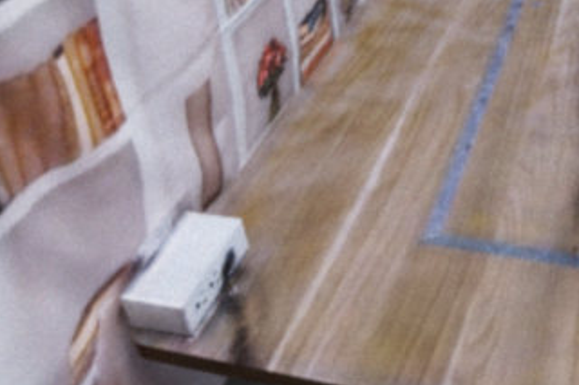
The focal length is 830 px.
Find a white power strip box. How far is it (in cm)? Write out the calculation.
Location: (189, 279)
Endpoints: (148, 329), (220, 217)
Apparent size = sqrt((220 - 148)^2 + (329 - 217)^2) = 133 px
True size: about 14.4 cm
Distance from the camera = focal length * true size / apparent size = 830 * 14.4 / 133 = 89.9 cm
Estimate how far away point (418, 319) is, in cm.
84.2
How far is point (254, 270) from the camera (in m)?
0.915
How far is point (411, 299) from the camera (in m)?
0.865
